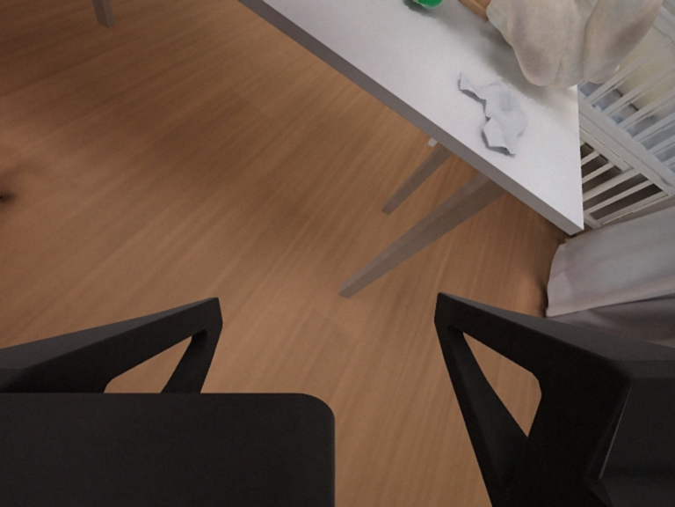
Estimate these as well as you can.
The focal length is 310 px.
which nearer the crumpled white wipe at x=498, y=107 vs point x=89, y=496: point x=89, y=496
farther from viewpoint point x=112, y=353 vs point x=455, y=220: point x=455, y=220
farther from lens, point x=513, y=343 or point x=310, y=490: point x=513, y=343
point x=544, y=78 camera depth: 48.1 cm
the crumpled white wipe at x=498, y=107–point x=83, y=356 distance: 52.7 cm
Euclidean point x=89, y=496–point x=544, y=78: 64.5 cm
